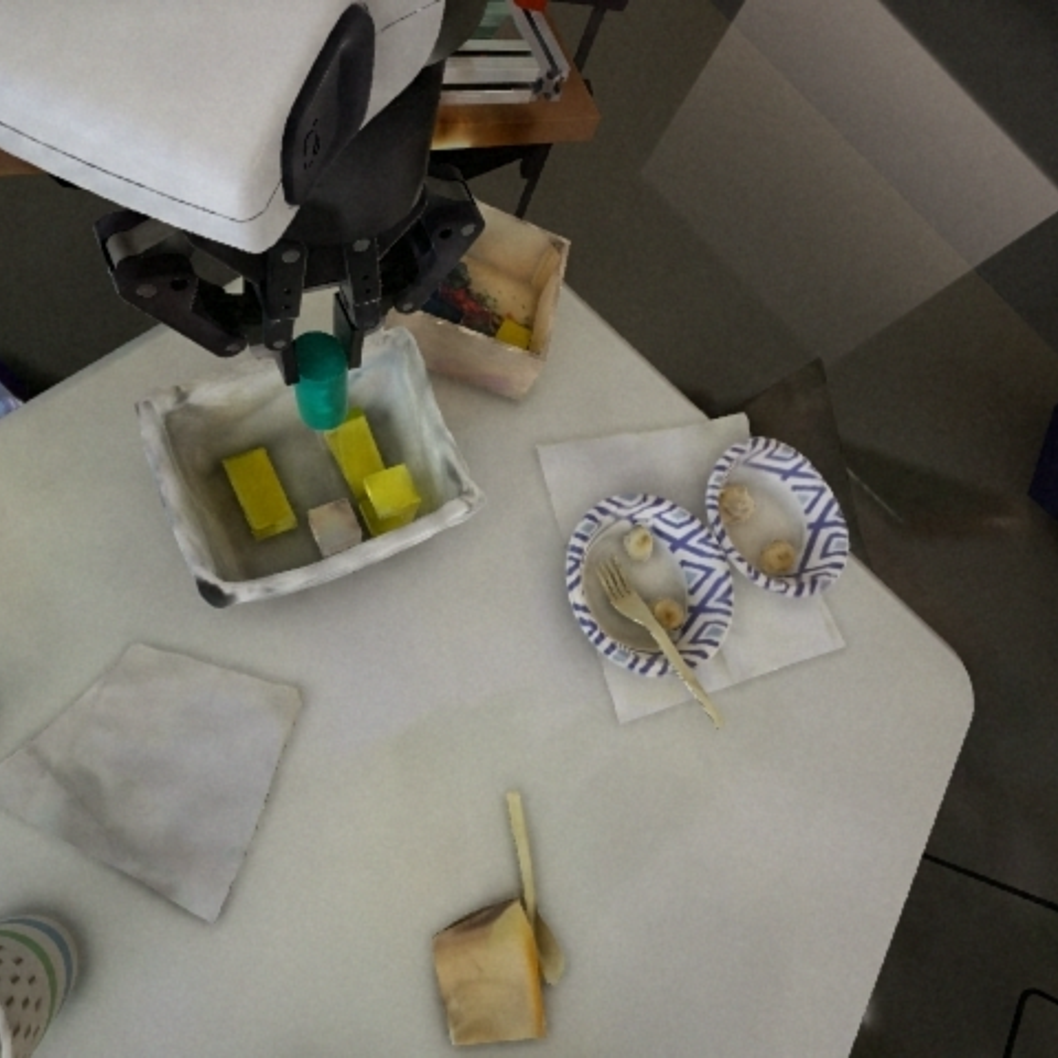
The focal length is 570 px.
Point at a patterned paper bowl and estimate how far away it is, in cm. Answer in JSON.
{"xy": [776, 468], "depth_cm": 55.0}
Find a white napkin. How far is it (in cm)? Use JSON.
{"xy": [173, 805], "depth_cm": 35.1}
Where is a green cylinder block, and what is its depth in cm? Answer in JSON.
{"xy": [318, 364], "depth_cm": 28.5}
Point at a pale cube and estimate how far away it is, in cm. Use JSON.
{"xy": [329, 519], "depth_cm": 39.8}
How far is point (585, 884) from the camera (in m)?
0.409
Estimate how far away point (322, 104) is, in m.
0.097
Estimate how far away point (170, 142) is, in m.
0.082
